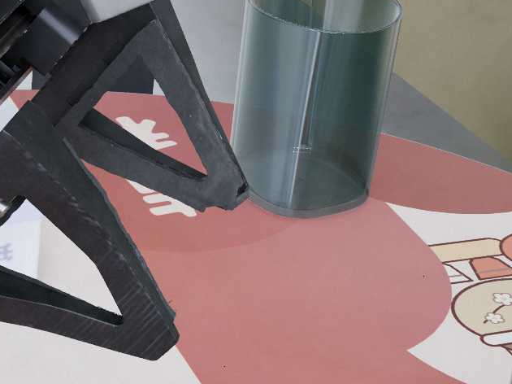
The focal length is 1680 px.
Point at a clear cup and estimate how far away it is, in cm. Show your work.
Pixel: (284, 90)
Edge pixels: (236, 82), (385, 110)
Size in the image = sqrt((385 - 236)^2 + (110 - 82)^2) = 152 px
Real size ≈ 6.6 cm
Depth = focal length * real size / size in the image = 1680 * 6.6 / 152 = 72.9 cm
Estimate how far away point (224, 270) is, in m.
0.69
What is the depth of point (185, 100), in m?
0.55
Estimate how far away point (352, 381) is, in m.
0.63
